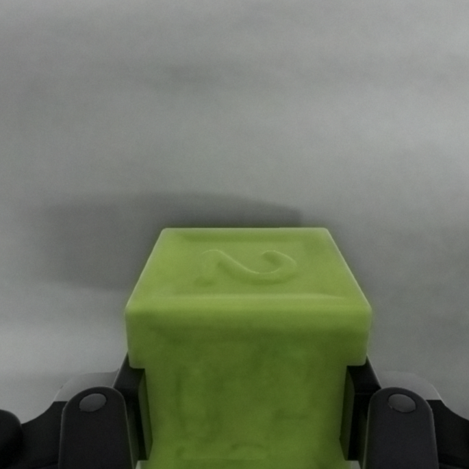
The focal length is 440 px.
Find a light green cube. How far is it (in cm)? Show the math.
Position in the image: (250, 326)
Endpoints: (128, 358), (366, 357)
Size in the image = √((366 - 128)² + (358 - 357)²) = 238 px
True size ≈ 5.3 cm
Distance = focal length · true size / size in the image = 440 · 5.3 / 238 = 9.8 cm
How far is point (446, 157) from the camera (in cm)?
15.0
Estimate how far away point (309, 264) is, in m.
0.120
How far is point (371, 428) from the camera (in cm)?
8.0
